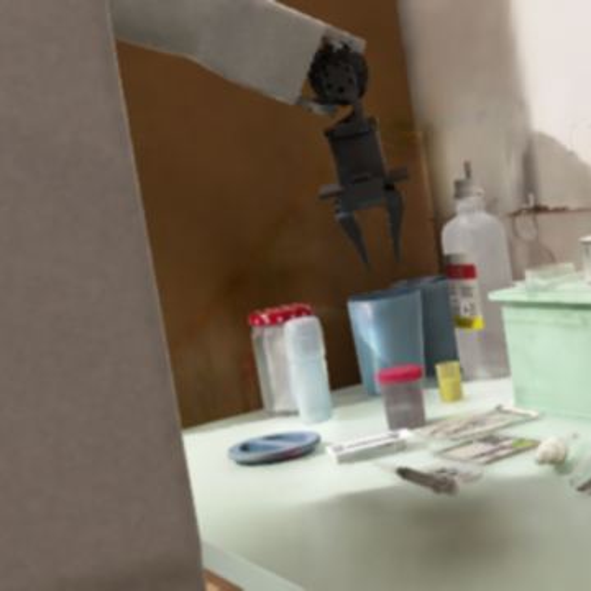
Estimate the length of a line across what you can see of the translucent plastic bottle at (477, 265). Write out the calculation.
Actual span: about 23.5 cm
Endpoints: (465, 179), (494, 378)
Span in the image = sqrt((494 - 465)^2 + (378 - 179)^2) = 201 px
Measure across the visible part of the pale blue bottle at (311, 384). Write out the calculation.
Actual span: about 7.1 cm
Endpoints: (307, 359), (319, 423)
Span in the image = sqrt((319 - 307)^2 + (423 - 359)^2) = 65 px
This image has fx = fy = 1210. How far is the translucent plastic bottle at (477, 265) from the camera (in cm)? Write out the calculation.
Depth = focal length * actual span / span in the image = 1210 * 23.5 / 201 = 141.5 cm
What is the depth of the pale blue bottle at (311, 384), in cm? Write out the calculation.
Depth = focal length * actual span / span in the image = 1210 * 7.1 / 65 = 132.2 cm
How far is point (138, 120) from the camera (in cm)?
139.9
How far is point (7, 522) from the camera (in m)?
0.543
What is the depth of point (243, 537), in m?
0.930
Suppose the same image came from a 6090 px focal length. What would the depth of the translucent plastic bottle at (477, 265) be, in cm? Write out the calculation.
Depth = focal length * actual span / span in the image = 6090 * 23.5 / 201 = 712.0 cm
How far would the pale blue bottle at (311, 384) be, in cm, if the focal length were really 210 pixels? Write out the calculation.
Depth = focal length * actual span / span in the image = 210 * 7.1 / 65 = 22.9 cm
